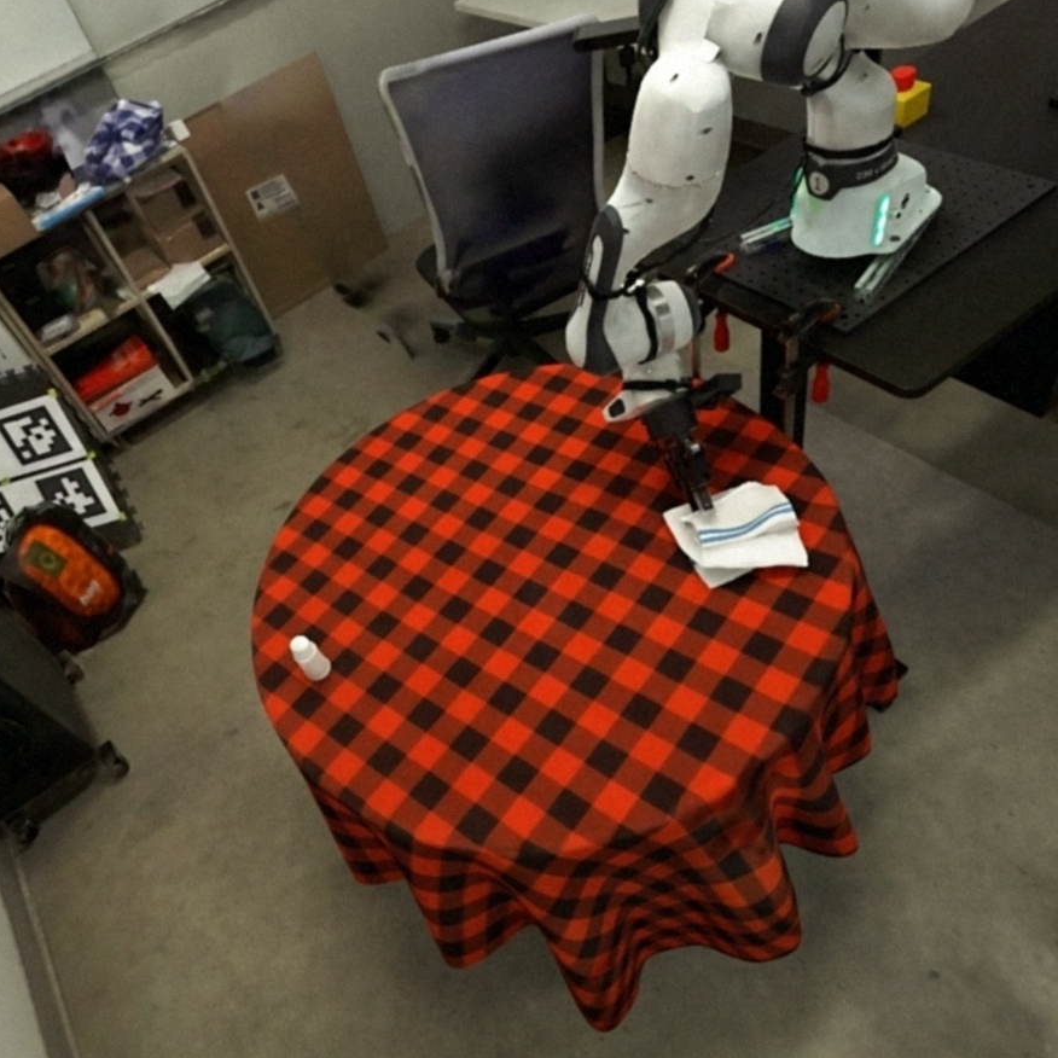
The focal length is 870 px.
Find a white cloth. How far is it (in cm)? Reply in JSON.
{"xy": [762, 532], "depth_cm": 121.6}
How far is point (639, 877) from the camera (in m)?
1.147
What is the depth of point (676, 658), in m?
1.166
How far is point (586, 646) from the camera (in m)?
1.214
